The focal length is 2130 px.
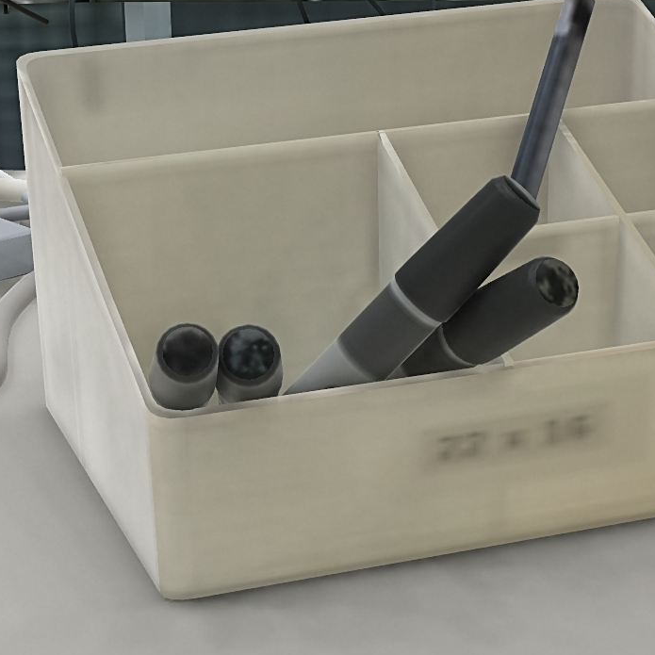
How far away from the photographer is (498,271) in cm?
64.8

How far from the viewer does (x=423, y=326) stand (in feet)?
1.912

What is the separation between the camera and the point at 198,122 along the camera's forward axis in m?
0.714

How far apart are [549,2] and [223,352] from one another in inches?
9.65

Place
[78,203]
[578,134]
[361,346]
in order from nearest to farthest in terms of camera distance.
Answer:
[361,346] → [78,203] → [578,134]

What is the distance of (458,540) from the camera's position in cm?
61.5

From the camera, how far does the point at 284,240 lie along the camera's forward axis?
0.675m

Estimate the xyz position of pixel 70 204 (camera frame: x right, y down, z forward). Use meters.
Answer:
(-0.077, -0.037, 0.634)

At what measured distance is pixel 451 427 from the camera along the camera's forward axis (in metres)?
0.600

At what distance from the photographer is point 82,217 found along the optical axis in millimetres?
651

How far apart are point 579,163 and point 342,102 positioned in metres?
0.094

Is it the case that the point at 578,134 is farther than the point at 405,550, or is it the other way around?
the point at 578,134

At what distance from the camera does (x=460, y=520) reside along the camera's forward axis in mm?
612

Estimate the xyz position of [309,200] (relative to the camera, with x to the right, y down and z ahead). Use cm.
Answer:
(-0.6, -4.0, 67.4)

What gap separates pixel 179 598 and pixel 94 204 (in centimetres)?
13.1

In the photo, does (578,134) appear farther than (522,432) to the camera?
Yes
